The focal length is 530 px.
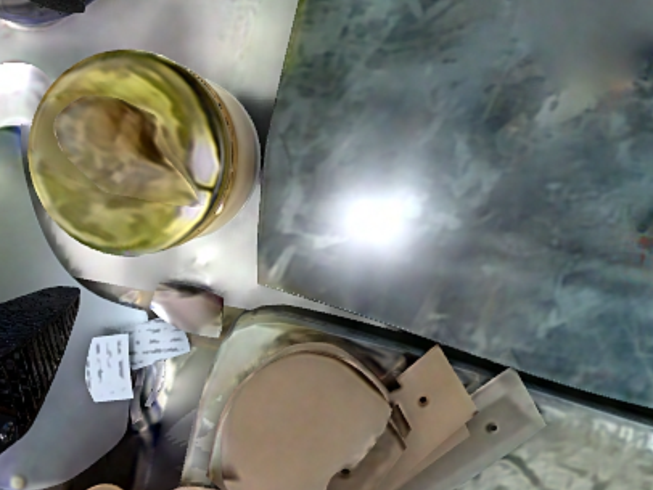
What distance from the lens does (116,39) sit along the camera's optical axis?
0.273m

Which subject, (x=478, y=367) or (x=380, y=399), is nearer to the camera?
(x=380, y=399)

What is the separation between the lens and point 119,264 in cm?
29.5

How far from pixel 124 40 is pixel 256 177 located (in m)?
0.107

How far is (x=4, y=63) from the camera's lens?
0.911 feet

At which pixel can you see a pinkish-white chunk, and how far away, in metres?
[172, 302], 0.288 metres

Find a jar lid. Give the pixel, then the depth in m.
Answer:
(134,114), 0.196 m

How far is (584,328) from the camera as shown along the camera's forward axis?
25.5 centimetres

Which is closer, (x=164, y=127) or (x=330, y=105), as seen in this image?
(x=164, y=127)

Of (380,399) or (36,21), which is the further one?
(36,21)

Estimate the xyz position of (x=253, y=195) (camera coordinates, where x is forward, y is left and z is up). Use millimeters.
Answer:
(286, 41, 28)

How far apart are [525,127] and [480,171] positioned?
0.028 m

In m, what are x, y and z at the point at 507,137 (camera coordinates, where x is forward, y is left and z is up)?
(0.246, -0.083, 0.051)

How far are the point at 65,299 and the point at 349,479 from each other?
0.474 feet

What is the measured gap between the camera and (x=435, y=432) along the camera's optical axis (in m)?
0.245

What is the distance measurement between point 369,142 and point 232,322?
13.1 centimetres

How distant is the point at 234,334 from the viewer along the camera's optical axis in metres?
0.263

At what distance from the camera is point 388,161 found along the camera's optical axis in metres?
0.250

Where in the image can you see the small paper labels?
[108,359]

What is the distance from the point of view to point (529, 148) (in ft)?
0.807
